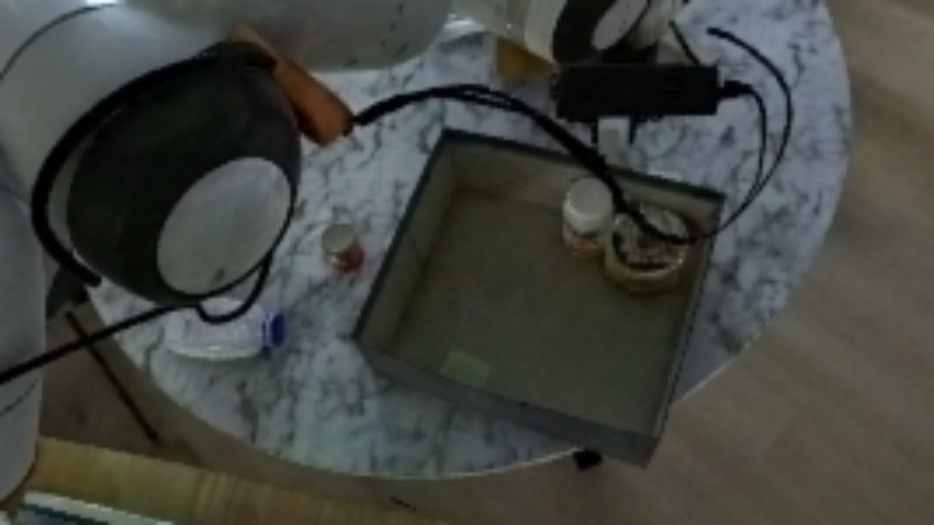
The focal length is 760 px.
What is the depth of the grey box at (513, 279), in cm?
82.1
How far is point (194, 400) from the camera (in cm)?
89.3
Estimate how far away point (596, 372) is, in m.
0.821
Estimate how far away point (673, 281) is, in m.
0.835
